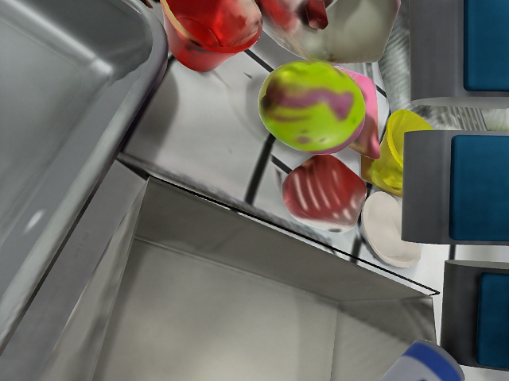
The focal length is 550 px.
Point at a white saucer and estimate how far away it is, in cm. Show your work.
Position in the image: (378, 232)
Opposite edges: (370, 194), (404, 267)
Apparent size = √((404 - 370)² + (267 - 194)²) = 81 px
Actual size ≈ 4.4 cm
Depth = focal length × actual size / apparent size = 550 × 4.4 / 81 = 29.9 cm
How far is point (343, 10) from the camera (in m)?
0.306
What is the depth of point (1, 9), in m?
0.242
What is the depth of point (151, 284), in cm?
22.4
